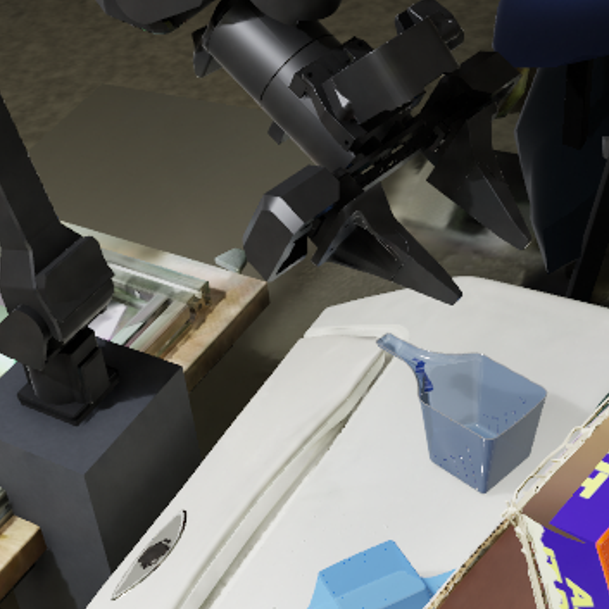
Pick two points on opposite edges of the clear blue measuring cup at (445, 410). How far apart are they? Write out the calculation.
Real size: about 7.5 cm
Endpoints: (427, 444), (477, 352)
Size in pixels = sqrt((477 - 427)^2 + (444 - 352)^2) = 105 px
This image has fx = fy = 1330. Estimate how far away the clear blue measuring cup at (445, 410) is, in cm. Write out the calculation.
Distance = focal length * real size / size in pixels = 1330 * 7.5 / 105 = 95.0 cm
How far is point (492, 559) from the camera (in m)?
0.59
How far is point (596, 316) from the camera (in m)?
1.05
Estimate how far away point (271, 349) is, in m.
2.44
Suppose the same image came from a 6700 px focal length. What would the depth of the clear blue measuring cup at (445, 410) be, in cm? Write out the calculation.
Distance = focal length * real size / size in pixels = 6700 * 7.5 / 105 = 478.6 cm
